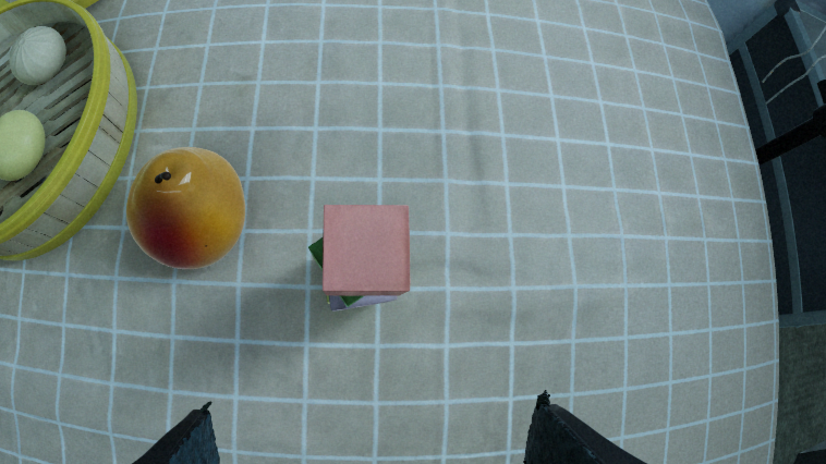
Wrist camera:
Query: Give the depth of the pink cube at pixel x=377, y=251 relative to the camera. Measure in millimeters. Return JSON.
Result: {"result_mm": 179}
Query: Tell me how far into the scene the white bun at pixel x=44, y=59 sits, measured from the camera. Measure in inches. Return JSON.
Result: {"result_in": 11.7}
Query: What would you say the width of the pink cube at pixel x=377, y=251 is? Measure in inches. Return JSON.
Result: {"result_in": 1.3}
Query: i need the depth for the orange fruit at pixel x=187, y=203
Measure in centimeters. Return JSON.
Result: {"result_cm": 24.5}
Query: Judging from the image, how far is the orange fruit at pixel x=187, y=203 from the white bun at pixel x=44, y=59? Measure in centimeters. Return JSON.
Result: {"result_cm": 20.3}
